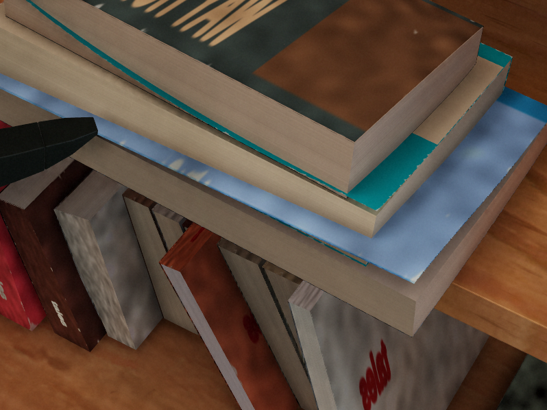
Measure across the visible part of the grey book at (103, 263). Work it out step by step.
Actual size ~ 4.6 cm
Opposite edges: (78, 273), (139, 249)
Size in the image = sqrt((139 - 78)**2 + (273 - 249)**2) = 66 px
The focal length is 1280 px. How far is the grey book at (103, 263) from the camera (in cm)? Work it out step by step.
Depth = focal length * actual size / size in the image = 1280 * 4.6 / 66 = 89.2 cm
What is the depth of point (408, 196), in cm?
52.9
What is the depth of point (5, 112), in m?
0.587
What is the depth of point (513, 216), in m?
0.592
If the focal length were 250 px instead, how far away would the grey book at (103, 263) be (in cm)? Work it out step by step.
Depth = focal length * actual size / size in the image = 250 * 4.6 / 66 = 17.4 cm
